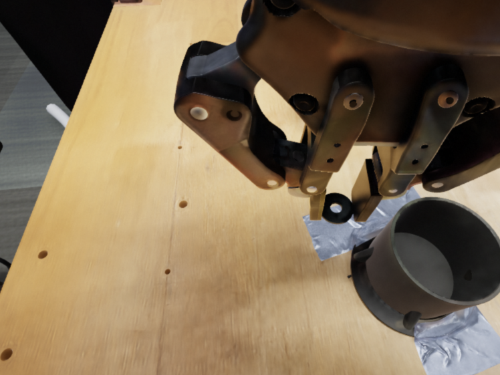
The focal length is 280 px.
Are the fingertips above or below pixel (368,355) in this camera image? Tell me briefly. The fingertips appear above pixel (368,355) in the camera image.
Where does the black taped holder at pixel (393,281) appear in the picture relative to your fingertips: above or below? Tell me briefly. In the picture, the black taped holder at pixel (393,281) is below the fingertips.
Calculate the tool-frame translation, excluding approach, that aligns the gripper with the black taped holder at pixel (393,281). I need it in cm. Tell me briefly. Shift 4.7 cm right and 3.5 cm down.
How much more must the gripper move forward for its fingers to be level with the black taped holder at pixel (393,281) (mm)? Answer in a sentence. The along-axis distance from the fingertips to the black taped holder at pixel (393,281) works out to 51 mm.
